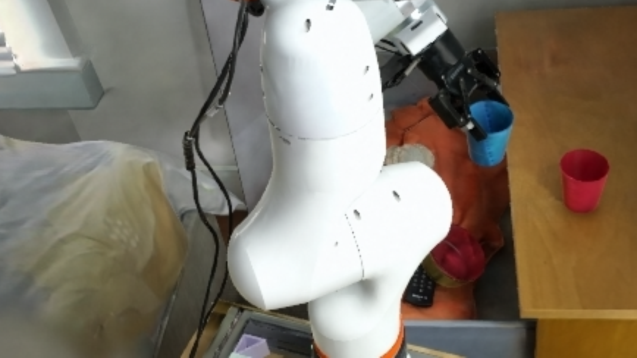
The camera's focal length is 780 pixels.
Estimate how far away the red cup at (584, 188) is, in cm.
127.5
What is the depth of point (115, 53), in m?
2.093
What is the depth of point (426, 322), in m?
1.256
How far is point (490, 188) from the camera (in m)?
1.653
